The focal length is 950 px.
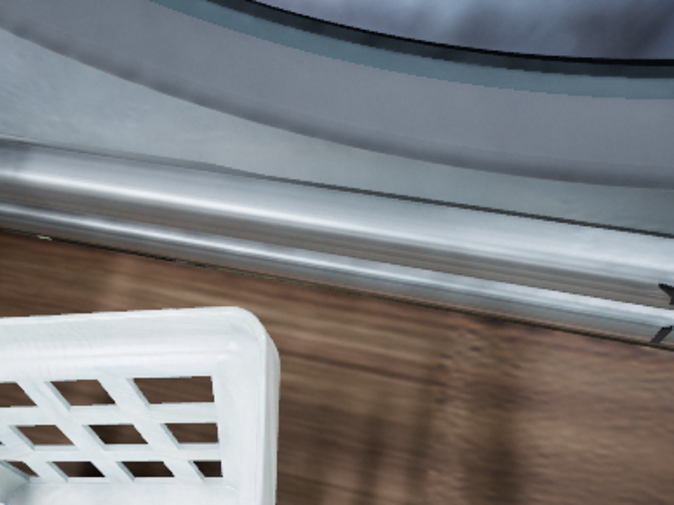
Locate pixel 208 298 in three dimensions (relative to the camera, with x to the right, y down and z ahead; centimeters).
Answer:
(-3.4, 1.2, 25.1)

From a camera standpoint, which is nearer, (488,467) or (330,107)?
(330,107)

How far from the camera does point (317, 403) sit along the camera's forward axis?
0.236 m

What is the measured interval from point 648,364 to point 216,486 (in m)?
0.104

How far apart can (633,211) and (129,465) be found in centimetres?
13.3

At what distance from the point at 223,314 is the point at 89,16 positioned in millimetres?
53

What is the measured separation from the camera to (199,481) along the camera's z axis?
209 millimetres

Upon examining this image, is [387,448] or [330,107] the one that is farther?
[387,448]

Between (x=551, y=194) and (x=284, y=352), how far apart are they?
8.2 centimetres

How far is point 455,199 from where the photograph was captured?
0.206m

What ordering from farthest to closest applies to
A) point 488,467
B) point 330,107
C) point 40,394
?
point 488,467 → point 40,394 → point 330,107

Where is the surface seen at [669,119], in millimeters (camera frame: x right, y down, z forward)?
(42, -17, 127)

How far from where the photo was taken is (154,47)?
0.438 feet

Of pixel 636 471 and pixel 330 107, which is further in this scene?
pixel 636 471

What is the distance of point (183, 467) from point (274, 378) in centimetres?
5.8

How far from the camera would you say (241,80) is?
136mm

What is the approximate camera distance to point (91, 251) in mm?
261

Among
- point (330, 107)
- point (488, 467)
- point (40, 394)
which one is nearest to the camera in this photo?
point (330, 107)

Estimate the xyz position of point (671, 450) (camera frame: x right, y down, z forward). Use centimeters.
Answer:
(7.4, 4.4, 22.1)

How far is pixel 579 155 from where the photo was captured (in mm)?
133

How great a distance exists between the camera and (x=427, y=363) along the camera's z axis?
0.236 metres

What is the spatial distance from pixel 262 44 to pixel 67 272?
0.146m

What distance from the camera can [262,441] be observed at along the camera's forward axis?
14.7 centimetres
